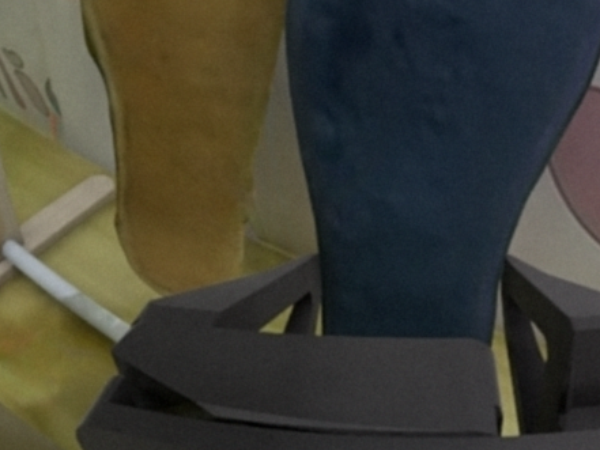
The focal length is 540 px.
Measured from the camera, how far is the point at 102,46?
170 millimetres

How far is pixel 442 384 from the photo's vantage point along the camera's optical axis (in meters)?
0.08

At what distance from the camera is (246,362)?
0.09 meters

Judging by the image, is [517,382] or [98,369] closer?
[517,382]

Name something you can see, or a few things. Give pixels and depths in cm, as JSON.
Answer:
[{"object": "navy fuzzy insole", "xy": [396, 67], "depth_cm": 13.1}]

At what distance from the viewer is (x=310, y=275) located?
16.4 cm

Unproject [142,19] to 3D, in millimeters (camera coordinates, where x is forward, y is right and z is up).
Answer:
(162, -54, 64)

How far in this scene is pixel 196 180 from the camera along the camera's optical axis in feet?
0.66

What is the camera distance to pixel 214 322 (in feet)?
0.33

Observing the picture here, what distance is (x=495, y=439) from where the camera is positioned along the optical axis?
69 millimetres

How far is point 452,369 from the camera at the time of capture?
0.08 m

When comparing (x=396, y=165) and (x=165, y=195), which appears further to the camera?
(x=165, y=195)

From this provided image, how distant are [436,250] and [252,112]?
7.6cm

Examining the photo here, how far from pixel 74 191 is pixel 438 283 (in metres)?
0.33

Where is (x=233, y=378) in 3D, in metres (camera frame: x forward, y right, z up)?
(0.092, -0.012, -0.027)

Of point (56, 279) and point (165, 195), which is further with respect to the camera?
point (56, 279)

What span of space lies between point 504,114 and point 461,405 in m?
0.09

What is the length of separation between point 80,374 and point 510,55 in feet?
0.94
